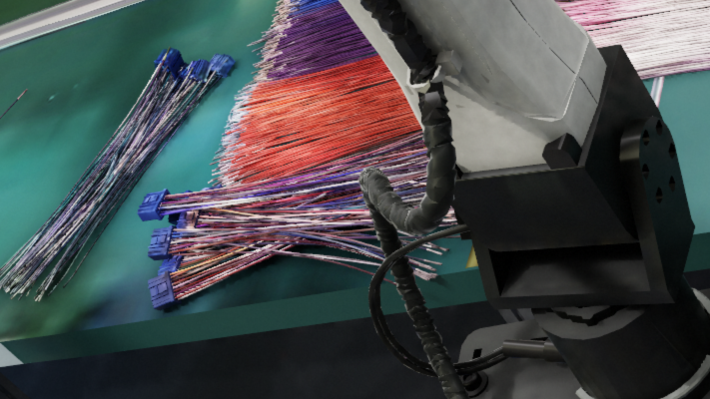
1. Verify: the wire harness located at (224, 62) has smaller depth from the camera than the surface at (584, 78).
no
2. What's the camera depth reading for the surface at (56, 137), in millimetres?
1108
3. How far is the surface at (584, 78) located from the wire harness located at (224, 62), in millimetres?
573
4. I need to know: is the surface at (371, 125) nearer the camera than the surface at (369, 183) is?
no
